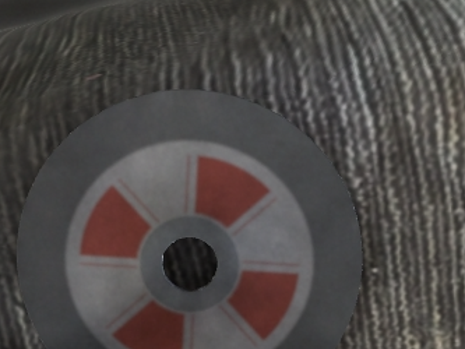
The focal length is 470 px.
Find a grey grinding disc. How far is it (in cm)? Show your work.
Pixel: (303, 302)
Edge pixels: (17, 256), (361, 256)
Apparent size = 361 - 17 = 344 px
Physical size ≈ 9.8 cm
Distance from the camera = focal length · physical size / apparent size = 470 · 9.8 / 344 = 13.4 cm
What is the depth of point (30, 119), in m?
0.135
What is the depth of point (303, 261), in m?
0.133
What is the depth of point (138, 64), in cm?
14.6
